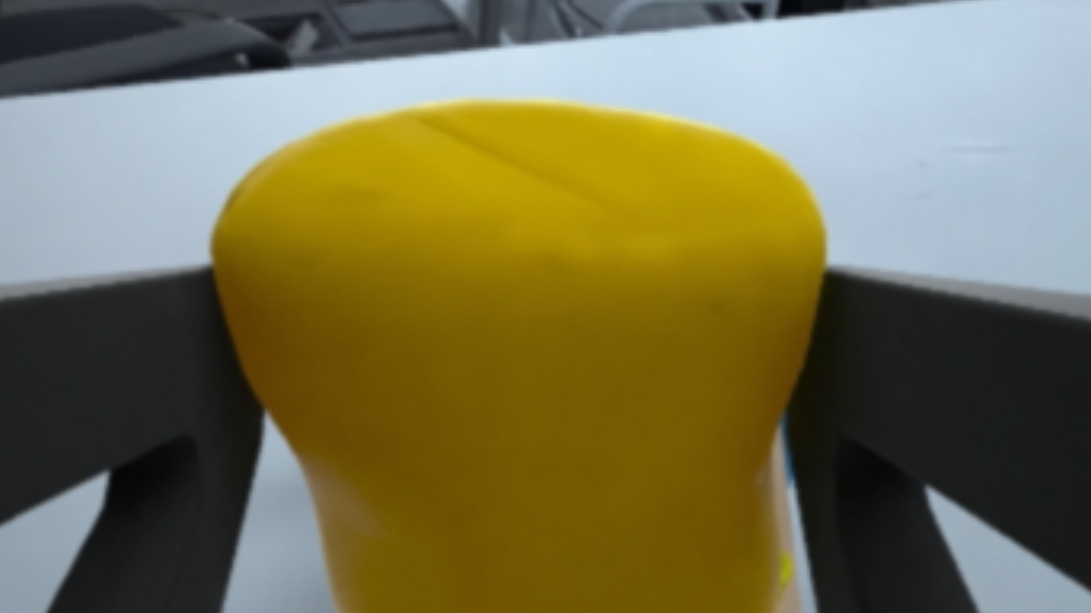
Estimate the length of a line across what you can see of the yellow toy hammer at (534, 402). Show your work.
True span ≈ 3.5 cm
Edge pixels: (258, 402), (787, 402)
Span in pixels = 787 - 258 = 529 px
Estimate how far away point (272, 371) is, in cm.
7.3
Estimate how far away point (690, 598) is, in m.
0.08
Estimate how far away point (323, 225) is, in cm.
6.9
